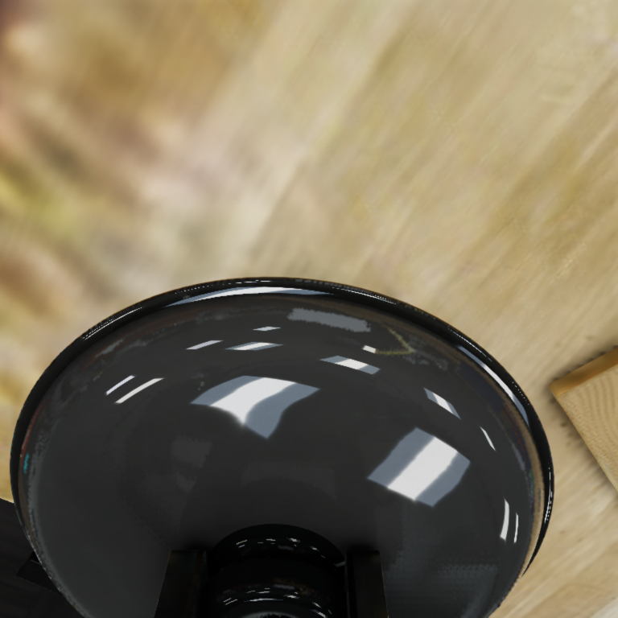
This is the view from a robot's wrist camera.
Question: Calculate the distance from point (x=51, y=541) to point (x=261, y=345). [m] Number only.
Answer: 0.066

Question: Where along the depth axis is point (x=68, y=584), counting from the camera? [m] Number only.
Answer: 0.130

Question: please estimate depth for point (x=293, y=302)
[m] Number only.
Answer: 0.105

